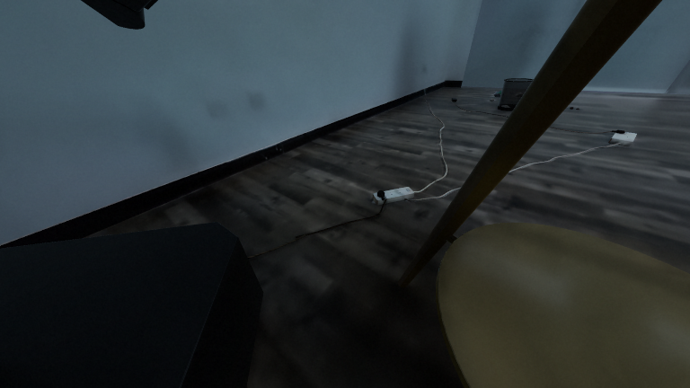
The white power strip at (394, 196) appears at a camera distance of 90.4 centimeters.
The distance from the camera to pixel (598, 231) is 72.4 centimeters.
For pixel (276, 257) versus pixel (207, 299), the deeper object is pixel (276, 257).
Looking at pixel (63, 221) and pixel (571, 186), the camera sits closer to pixel (63, 221).
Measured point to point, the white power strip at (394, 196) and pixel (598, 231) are 71.0 centimeters apart.
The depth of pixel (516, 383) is 20.1 centimeters.
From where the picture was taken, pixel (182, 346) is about 26.7 centimeters away.
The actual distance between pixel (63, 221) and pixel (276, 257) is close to 83.5 centimeters.
